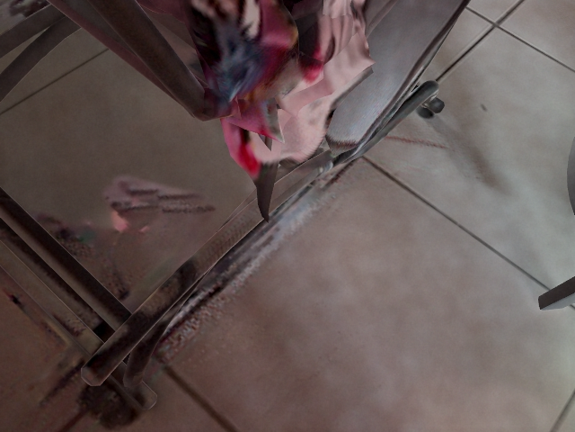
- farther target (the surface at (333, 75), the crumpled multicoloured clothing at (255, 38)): the surface at (333, 75)
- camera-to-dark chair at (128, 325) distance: 58.8 cm
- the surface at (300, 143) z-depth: 52.0 cm
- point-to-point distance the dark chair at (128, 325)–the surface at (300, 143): 24.6 cm
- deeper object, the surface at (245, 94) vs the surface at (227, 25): the surface at (245, 94)
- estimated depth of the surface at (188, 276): 62.6 cm
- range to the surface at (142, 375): 72.7 cm
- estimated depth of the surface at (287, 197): 69.1 cm
